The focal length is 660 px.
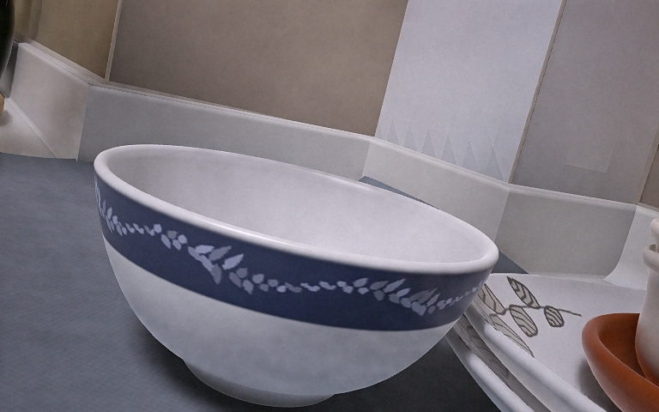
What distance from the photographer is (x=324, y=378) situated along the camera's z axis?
0.534ft

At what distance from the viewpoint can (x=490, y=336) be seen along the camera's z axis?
17.6 cm

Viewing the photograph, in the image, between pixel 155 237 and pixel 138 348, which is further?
pixel 138 348

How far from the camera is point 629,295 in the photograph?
0.917 feet

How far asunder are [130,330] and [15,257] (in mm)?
67

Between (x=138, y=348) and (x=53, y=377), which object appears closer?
(x=53, y=377)

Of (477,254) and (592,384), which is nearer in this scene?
(477,254)

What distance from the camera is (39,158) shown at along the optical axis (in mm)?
403

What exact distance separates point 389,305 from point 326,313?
0.048ft

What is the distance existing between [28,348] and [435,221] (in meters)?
0.14

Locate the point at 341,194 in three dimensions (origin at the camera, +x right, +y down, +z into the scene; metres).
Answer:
(0.005, -0.004, 0.253)

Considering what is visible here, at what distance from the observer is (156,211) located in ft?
0.48

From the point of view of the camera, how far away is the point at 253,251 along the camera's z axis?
0.462ft

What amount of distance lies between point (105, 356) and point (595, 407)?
132mm

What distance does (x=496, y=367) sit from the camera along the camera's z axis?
212 mm

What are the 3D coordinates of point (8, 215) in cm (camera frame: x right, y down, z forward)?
(-14.4, 0.4, 29.4)

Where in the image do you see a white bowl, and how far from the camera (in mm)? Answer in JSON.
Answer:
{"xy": [266, 257], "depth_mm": 141}

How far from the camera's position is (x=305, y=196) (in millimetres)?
254
